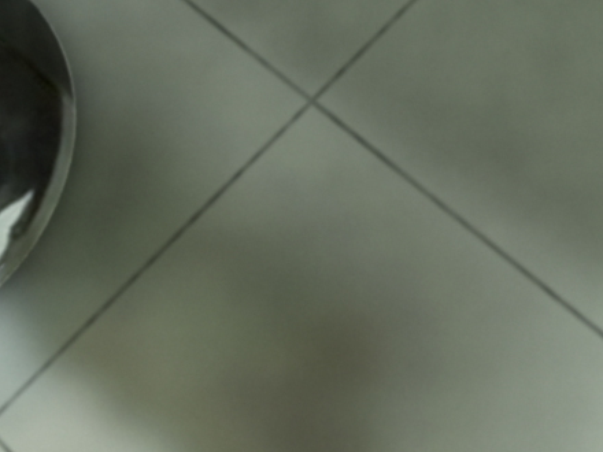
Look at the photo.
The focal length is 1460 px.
Measure how far the surface at x=378, y=288 and the surface at x=310, y=297 are from each other.
Options: 10 centimeters | 3 centimeters | 2 centimeters | 6 centimeters
6 centimeters
depth of the surface at x=528, y=52
Options: 128 centimeters | 19 centimeters | 67 centimeters | 35 centimeters
128 centimeters
From the camera, how far is the surface at x=378, y=288?
Options: 209 centimeters | 122 centimeters
122 centimeters
Please tell me the depth of the surface at x=310, y=297 as seen from the camera.
Options: 175 centimeters | 122 centimeters
122 centimeters
what depth is the surface at x=404, y=92 at
Options: 128 centimeters | 209 centimeters | 79 centimeters
128 centimeters
What depth does the camera see the surface at x=554, y=371 at?
Options: 64 centimeters | 117 centimeters
117 centimeters
Determine the distance from the surface at x=431, y=258 to the surface at x=166, y=428.
Options: 26 centimeters | 50 centimeters
26 centimeters
